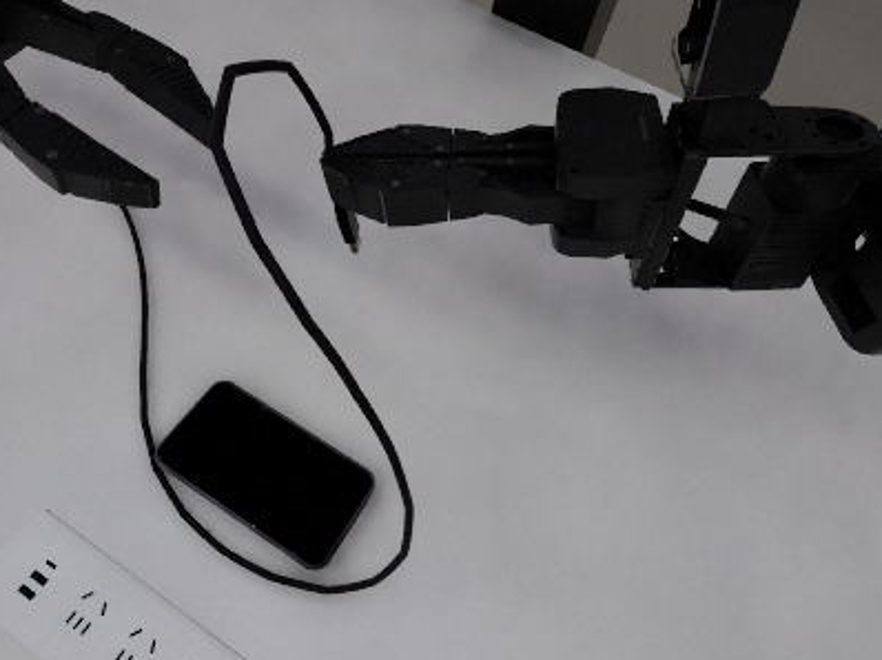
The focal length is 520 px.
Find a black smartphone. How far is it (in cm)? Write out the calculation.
Pixel: (329, 492)
Edges: (184, 416), (352, 528)
Apparent size = √((352 - 184)² + (528 - 416)²) = 202 px
True size ≈ 15.3 cm
Depth = focal length · true size / apparent size = 520 · 15.3 / 202 = 39.4 cm
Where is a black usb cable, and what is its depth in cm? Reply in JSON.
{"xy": [322, 339], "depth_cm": 22.3}
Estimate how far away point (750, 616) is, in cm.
38.4
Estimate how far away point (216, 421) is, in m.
0.396
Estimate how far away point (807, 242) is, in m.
0.275
